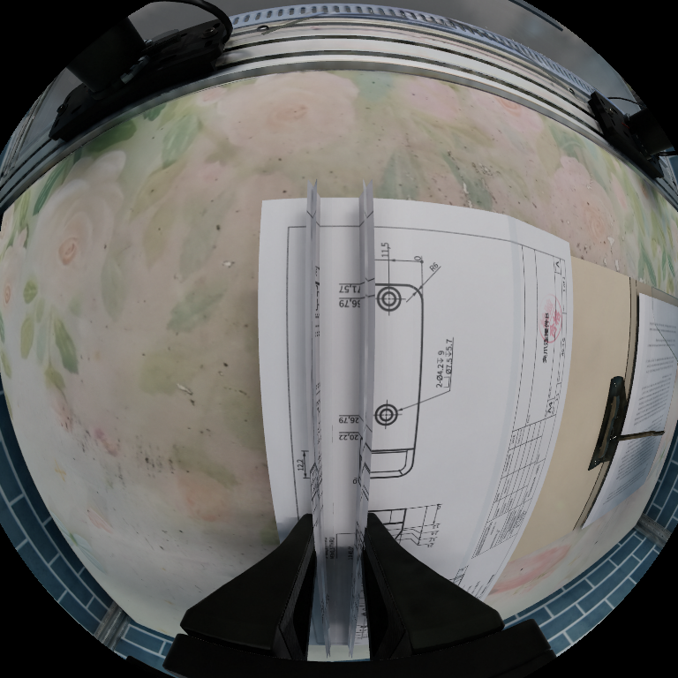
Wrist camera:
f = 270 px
- I'd like to know the distance between the white printed document @ (636, 376) and point (563, 218). [m] Leave out the unit.
= 0.202
- The white printed document @ (636, 376) further away than point (79, 223)?
= yes
- quick check: point (624, 351) or point (493, 290) closer to cam?
= point (493, 290)
- How far from the camera would you say point (445, 410) is? [m] Leave out the unit.
= 0.090
- Give the depth of point (148, 154) relative to the camera. [m] Leave out the unit.
= 0.122
- Which one is more in the foreground, point (448, 282) or point (563, 218)?
= point (448, 282)
- Not the pixel distance, the real one: how far is point (448, 282) from point (493, 290)? [m] Leave out the unit.
= 0.019
